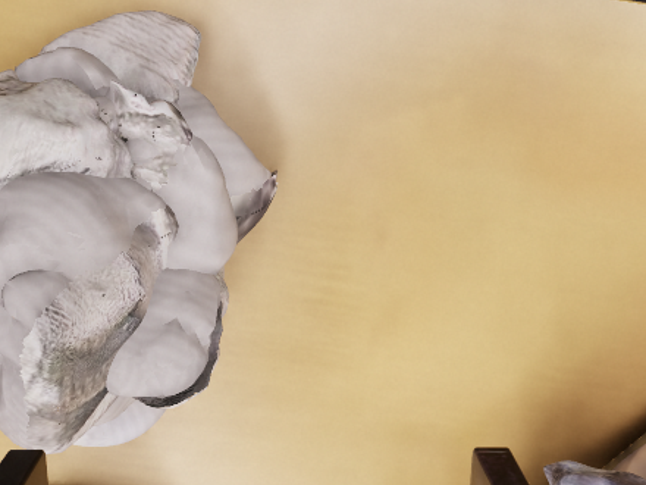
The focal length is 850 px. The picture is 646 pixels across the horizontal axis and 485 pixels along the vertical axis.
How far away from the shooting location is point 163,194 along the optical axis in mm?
346

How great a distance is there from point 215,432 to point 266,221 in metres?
0.119

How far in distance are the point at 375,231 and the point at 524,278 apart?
8.3cm

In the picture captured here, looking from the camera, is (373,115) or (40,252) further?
(373,115)

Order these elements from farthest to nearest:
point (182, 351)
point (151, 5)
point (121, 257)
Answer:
point (151, 5)
point (182, 351)
point (121, 257)

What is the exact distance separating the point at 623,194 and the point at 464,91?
0.323ft

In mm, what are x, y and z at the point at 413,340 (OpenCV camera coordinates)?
(48, 52, 450)

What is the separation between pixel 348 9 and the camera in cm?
41.3

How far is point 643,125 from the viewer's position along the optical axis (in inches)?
17.07

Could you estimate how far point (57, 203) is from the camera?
302 mm

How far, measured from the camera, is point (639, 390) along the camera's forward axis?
1.522ft

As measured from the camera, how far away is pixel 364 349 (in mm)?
450

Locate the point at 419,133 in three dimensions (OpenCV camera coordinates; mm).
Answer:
(48, -55, 427)

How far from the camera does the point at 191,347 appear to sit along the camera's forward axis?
1.118ft

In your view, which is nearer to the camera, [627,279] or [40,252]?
[40,252]

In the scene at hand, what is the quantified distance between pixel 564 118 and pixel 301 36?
138 mm

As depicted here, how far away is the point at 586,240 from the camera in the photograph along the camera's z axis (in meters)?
0.444

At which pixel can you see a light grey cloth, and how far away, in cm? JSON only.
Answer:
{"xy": [68, 218], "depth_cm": 30.1}
